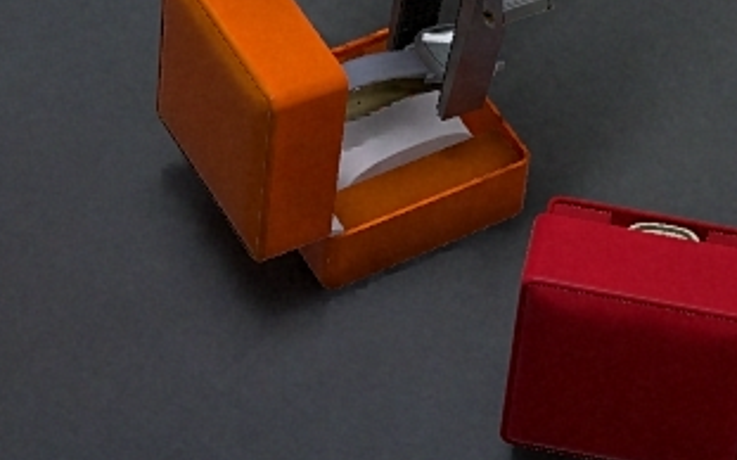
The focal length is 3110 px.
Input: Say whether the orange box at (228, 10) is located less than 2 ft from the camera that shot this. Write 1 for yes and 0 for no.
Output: 0
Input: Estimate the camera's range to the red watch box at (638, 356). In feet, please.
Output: 4.0 ft.
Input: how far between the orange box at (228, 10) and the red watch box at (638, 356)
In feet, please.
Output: 0.7 ft.
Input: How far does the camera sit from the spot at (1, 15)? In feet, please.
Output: 4.8 ft.
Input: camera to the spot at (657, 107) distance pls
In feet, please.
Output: 4.8 ft.
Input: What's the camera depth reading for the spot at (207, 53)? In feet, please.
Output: 4.2 ft.
